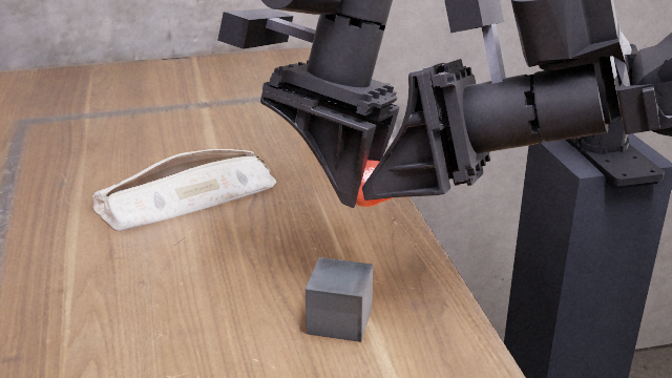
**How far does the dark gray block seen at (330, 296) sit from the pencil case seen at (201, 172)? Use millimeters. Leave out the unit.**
302

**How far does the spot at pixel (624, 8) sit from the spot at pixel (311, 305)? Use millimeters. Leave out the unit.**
1113

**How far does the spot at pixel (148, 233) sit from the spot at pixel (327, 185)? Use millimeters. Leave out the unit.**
229

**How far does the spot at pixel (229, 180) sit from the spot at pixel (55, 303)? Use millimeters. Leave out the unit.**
259

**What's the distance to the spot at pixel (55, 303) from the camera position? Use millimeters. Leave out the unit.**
786

